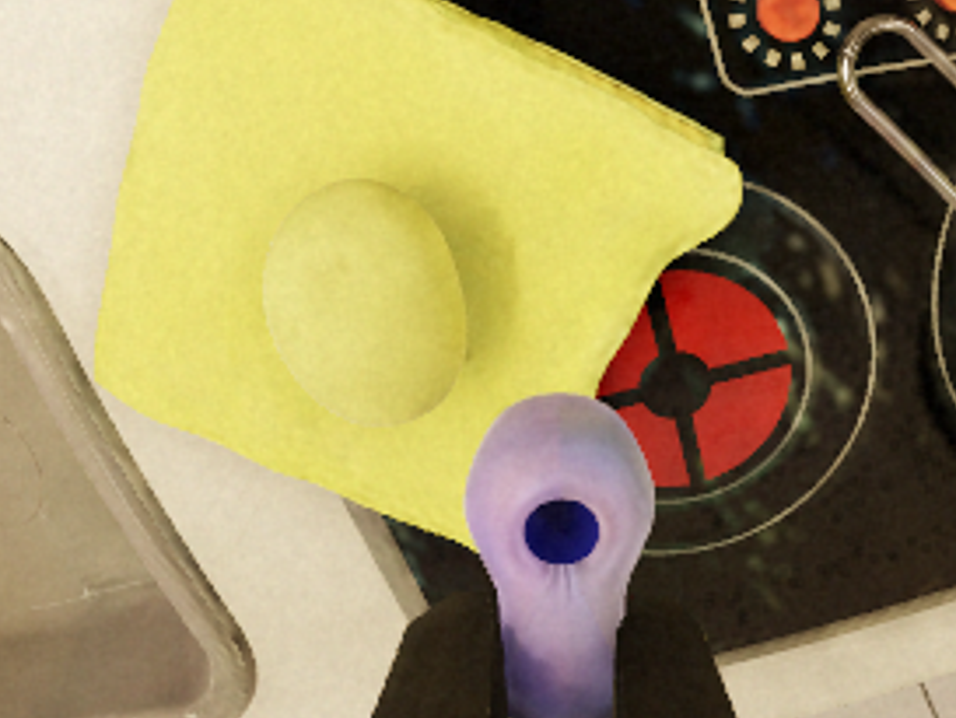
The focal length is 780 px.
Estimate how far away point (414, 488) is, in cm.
16.7
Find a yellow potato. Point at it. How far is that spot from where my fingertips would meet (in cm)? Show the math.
Where the fingertips would meet: at (562, 636), depth ≈ 11.7 cm
Yellow potato: at (348, 239), depth ≈ 11.1 cm
Forward = object depth − fingertip depth = 11.1 − 11.7 = -0.6 cm
Right of the fingertips ≈ -3.2 cm
Down from the fingertips ≈ -6.0 cm
Distance = √(forward² + right² + down²) = √((-0.6)² + (-3.2)² + (-6.0)²) = 6.8 cm
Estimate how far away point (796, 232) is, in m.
0.149
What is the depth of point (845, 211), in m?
0.147
